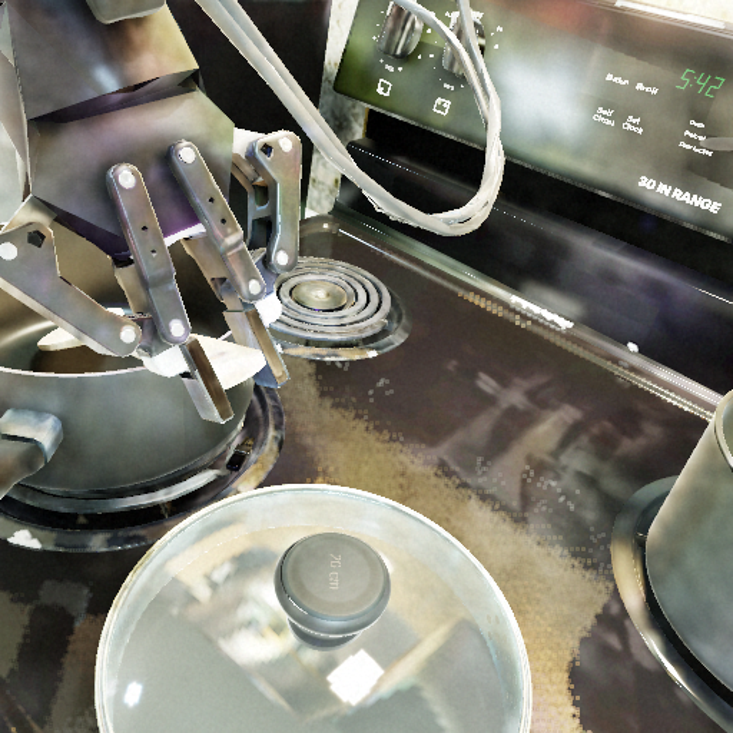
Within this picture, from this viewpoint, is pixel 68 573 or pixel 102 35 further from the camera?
pixel 68 573

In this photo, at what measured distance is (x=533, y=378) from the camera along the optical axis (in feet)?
1.932

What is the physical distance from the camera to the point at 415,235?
0.749 meters

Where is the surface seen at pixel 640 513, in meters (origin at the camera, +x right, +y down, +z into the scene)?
(0.194, 0.104, 0.464)

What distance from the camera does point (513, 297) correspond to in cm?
69.2

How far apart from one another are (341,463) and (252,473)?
0.064 m

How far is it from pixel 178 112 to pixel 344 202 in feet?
1.850

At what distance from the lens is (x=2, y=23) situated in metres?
0.205

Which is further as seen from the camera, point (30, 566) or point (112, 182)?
point (30, 566)

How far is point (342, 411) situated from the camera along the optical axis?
1.680ft

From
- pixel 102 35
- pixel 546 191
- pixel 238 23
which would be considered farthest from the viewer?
pixel 546 191

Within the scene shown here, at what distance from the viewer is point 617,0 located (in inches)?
21.33

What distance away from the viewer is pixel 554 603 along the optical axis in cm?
39.5

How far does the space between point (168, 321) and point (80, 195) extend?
53mm

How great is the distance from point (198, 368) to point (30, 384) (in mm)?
129

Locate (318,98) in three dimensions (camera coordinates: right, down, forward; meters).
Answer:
(-0.058, -0.324, 0.790)

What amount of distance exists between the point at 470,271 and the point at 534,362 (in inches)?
6.02

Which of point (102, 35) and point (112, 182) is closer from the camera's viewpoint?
point (102, 35)

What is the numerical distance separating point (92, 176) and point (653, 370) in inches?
21.10

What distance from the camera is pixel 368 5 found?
67.1 cm

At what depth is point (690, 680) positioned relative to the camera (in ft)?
1.192

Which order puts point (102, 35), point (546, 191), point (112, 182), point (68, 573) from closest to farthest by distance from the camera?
1. point (102, 35)
2. point (112, 182)
3. point (68, 573)
4. point (546, 191)

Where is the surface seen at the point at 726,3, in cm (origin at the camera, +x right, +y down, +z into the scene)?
(30.5, -30.8, 55.6)
